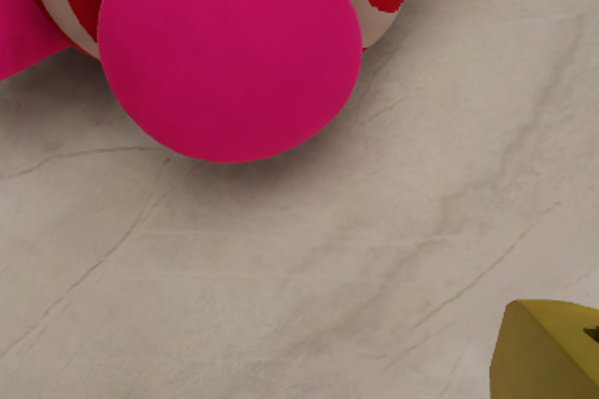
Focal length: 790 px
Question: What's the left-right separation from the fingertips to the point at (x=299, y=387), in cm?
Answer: Right by 1.4 centimetres.

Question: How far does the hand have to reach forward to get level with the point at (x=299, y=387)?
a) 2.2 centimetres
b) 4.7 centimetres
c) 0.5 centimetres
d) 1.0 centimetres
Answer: b

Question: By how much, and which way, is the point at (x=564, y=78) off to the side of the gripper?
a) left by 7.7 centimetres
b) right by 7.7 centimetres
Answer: b

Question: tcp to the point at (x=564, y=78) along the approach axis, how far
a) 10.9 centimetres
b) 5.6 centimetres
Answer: a

